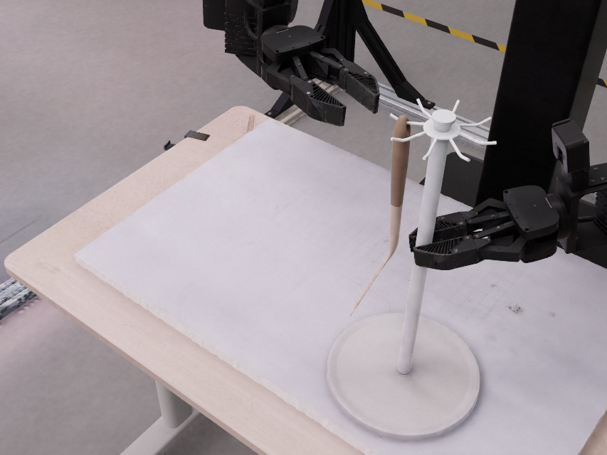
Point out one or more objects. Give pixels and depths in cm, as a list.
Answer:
- white utensil stand [402,368]: 109.3 cm
- slotted spatula [400,154]: 86.8 cm

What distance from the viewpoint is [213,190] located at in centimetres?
141.5

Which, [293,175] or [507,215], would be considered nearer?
[507,215]

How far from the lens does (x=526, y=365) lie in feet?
3.709

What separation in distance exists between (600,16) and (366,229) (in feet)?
1.842

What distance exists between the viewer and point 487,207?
0.975m

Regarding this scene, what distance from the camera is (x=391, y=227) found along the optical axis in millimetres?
946

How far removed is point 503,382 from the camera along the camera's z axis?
3.633 ft

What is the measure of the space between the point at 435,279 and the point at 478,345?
0.461ft

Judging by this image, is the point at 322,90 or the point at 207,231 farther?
the point at 207,231

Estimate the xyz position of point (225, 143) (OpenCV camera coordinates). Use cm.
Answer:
(-15.1, -16.3, 155.0)

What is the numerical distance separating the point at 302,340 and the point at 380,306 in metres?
0.135

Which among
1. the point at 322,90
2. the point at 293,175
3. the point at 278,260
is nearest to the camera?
the point at 322,90

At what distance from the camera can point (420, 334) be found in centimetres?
115.5

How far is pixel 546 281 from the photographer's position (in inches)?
49.34

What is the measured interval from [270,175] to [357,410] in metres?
0.533

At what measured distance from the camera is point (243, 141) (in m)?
1.526

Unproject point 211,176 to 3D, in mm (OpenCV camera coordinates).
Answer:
(-167, -92, 1445)
